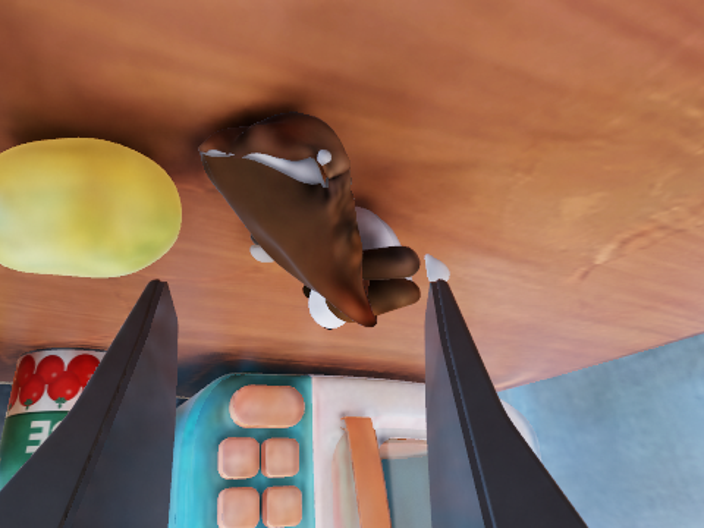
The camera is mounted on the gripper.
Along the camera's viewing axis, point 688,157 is 15.4cm out.
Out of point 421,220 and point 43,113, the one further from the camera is point 421,220.
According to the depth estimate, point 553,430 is 48.1cm from the camera.
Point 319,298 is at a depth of 17.0cm.
